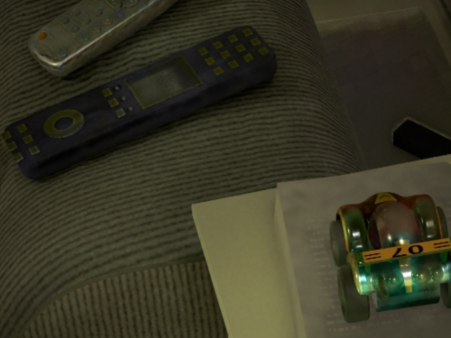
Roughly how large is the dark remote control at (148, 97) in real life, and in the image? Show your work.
True span ≈ 19.7 cm
Opposite edges: (12, 156), (269, 46)
Span in pixels = √((269 - 12)² + (156 - 46)²) = 280 px
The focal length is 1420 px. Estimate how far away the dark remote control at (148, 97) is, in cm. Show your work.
Depth = focal length × true span / span in pixels = 1420 × 19.7 / 280 = 99.9 cm
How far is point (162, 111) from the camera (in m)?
0.99
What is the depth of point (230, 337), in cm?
77.1
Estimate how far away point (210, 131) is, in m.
1.00
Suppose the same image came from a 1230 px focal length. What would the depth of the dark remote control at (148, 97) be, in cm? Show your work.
Depth = focal length × true span / span in pixels = 1230 × 19.7 / 280 = 86.5 cm
